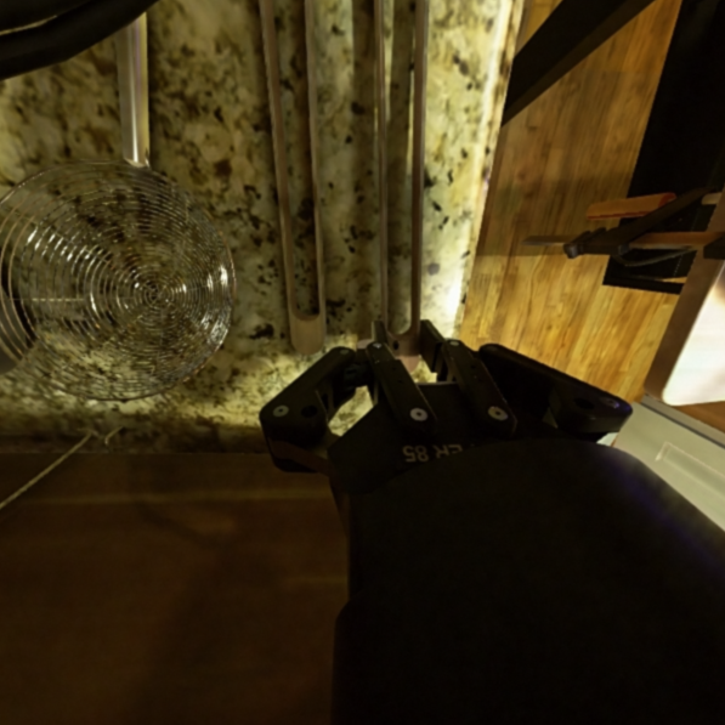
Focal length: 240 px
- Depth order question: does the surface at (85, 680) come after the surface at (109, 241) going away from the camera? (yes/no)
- No
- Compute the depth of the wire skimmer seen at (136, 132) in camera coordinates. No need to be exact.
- 12 cm
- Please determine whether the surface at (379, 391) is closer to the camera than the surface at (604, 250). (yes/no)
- Yes
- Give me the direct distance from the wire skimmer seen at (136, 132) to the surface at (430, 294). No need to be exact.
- 20 cm
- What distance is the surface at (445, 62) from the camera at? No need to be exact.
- 13 cm
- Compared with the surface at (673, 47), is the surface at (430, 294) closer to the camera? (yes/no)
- Yes
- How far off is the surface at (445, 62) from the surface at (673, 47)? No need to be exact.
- 77 cm
